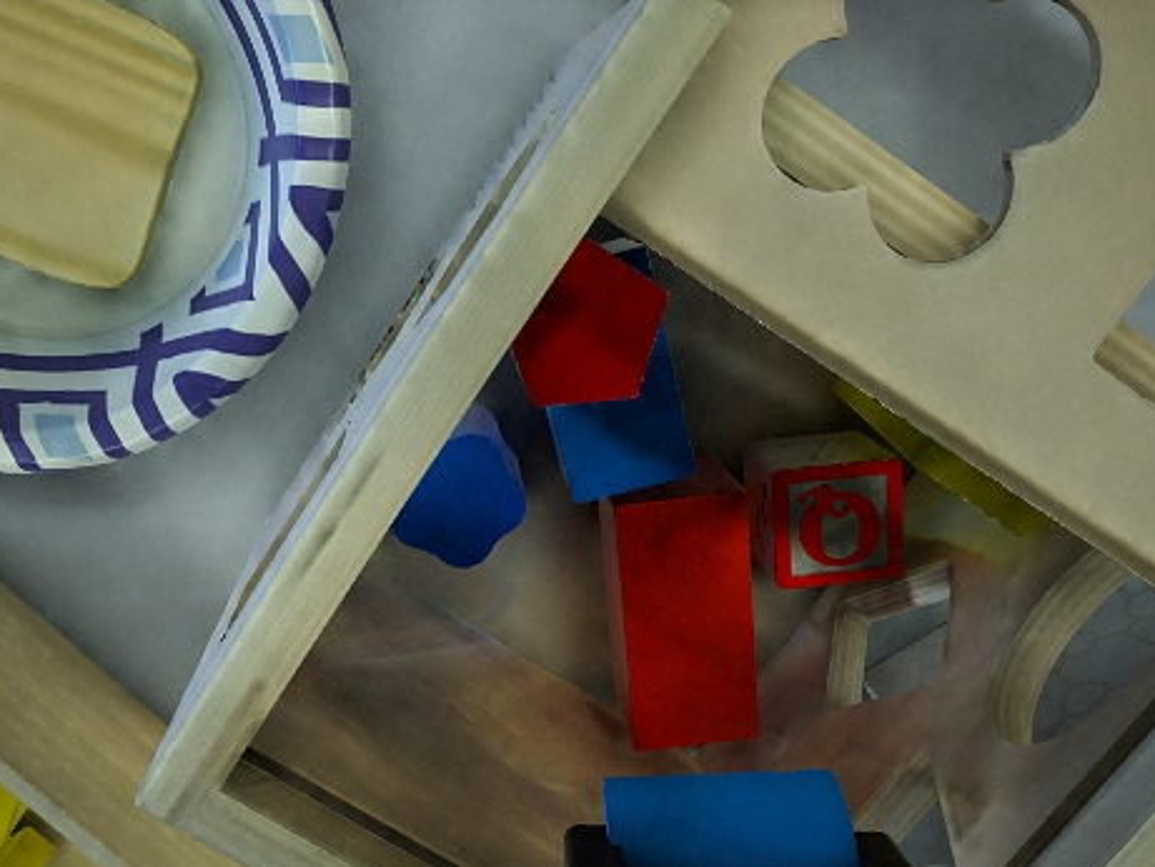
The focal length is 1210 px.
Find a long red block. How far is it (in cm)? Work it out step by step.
Pixel: (660, 632)
Edges: (608, 610), (751, 597)
Apparent size = sqrt((751 - 608)^2 + (610 - 597)^2) = 144 px
Physical size: about 3.6 cm
Distance from the camera = focal length * physical size / apparent size = 1210 * 3.6 / 144 = 30.2 cm
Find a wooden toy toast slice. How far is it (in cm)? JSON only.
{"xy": [31, 149], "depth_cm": 28.0}
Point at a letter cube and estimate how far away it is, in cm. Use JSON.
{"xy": [843, 514], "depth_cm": 27.6}
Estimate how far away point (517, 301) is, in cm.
16.1
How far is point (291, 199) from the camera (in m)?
0.26
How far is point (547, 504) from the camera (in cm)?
30.7
